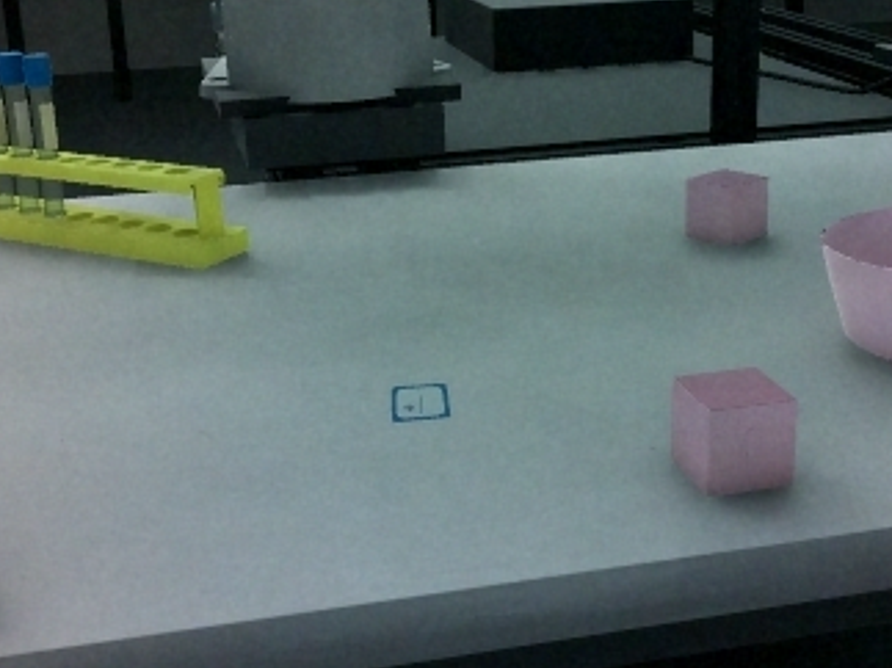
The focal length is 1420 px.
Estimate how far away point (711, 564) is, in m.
0.478
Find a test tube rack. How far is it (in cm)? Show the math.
Pixel: (136, 227)
Edges: (96, 253), (107, 157)
Apparent span = √((107 - 96)² + (253 - 157)²) = 97 px
Physical span ≈ 5.7 cm
Depth = focal length · physical span / apparent span = 1420 · 5.7 / 97 = 83.4 cm
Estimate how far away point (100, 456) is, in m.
0.565
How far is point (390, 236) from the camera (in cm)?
85.8
